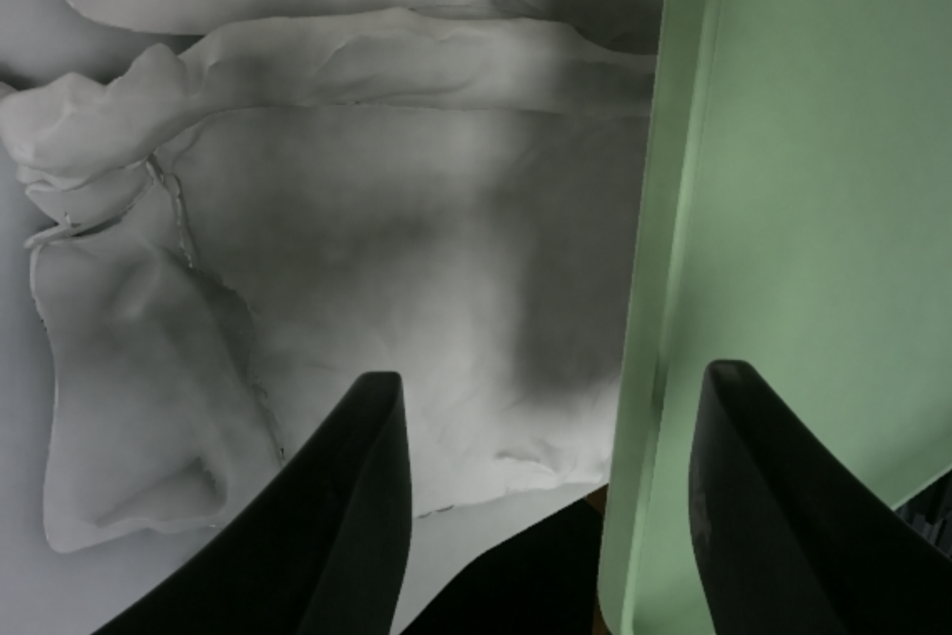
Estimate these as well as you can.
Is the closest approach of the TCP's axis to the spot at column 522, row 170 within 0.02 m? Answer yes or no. No
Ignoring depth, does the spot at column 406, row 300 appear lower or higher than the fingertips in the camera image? Higher
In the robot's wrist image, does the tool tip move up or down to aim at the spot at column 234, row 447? Down
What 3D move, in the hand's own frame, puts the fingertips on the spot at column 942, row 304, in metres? 0.132 m right, 0.070 m down and 0.149 m forward
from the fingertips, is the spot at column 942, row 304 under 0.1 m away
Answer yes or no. No
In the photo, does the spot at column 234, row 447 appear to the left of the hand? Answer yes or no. Yes
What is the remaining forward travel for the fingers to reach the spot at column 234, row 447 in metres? Approx. 0.102 m
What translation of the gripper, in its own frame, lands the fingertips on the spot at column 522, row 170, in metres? 0.006 m left, 0.039 m down and 0.188 m forward
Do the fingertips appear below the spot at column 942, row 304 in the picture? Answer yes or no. Yes
